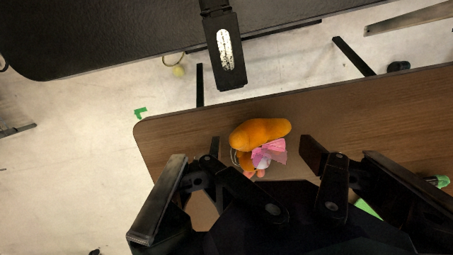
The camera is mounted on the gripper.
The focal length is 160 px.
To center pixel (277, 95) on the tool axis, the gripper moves 2.1 cm to the right and 4.2 cm up.
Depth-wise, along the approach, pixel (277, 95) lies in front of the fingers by 1.8 cm.
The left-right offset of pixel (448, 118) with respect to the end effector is 20.7 cm to the right.
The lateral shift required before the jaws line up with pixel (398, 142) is 16.4 cm to the right.
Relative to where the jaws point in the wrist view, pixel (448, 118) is 1.8 cm up.
